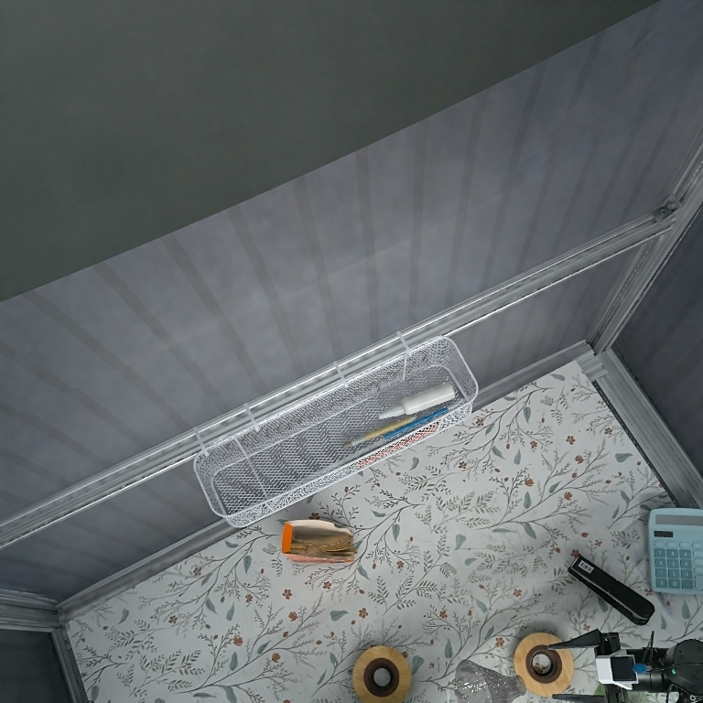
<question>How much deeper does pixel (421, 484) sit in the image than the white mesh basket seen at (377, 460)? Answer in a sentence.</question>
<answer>Pixel (421, 484) is farther by 0.33 meters.</answer>
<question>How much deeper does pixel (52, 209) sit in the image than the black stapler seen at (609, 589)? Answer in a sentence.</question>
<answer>Pixel (52, 209) is farther by 0.83 meters.</answer>
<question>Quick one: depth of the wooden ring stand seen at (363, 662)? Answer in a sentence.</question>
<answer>It's roughly 1.27 meters from the lens.</answer>
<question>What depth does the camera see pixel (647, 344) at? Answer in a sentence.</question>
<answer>The depth is 1.37 meters.</answer>
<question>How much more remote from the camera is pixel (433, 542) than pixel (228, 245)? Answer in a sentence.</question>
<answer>My estimate is 0.74 meters.</answer>
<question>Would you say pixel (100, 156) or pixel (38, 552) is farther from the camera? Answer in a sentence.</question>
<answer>Pixel (100, 156) lies farther out.</answer>
